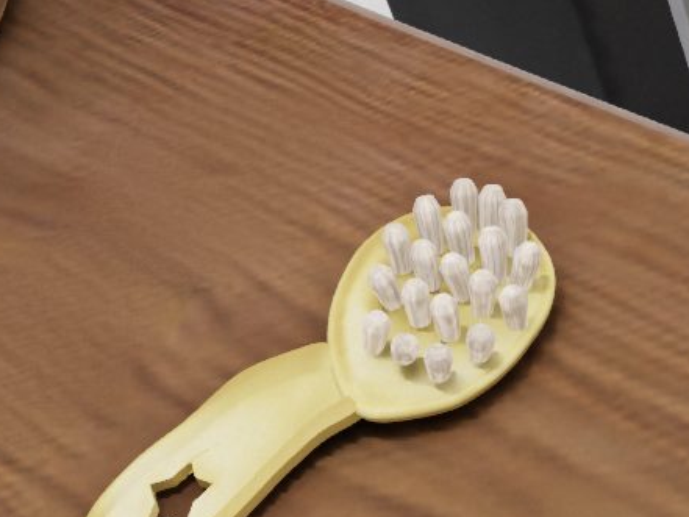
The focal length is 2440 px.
### Tell me the distance from the camera to the yellow hairbrush at (489, 272). Give it in mm. Tell me briefly.
448 mm or so.

### Guess how far the point at (224, 106) is from the lens. Give it in mm. Tell me briefly.
It's about 551 mm away.

### What's the straight distance from the yellow hairbrush at (489, 272) over to the point at (142, 41) (mm)? Tell me briefly.
Around 166 mm, point to point.

### how far away is the point at (266, 67) from the camera in this shot
Give it in mm. Tell me briefly.
558 mm, roughly.

### How far does the point at (458, 150) lie from the point of view of this shot (mm)? Tell me briefly.
Maybe 509 mm.

### what is distance of the point at (594, 499) to the camera
Give it in mm. Tell me briefly.
That's 419 mm.

### Need to know if the point at (677, 461) is further from the camera than the point at (142, 41).
No.

### The point at (47, 88): less than 400 mm from camera?
No.

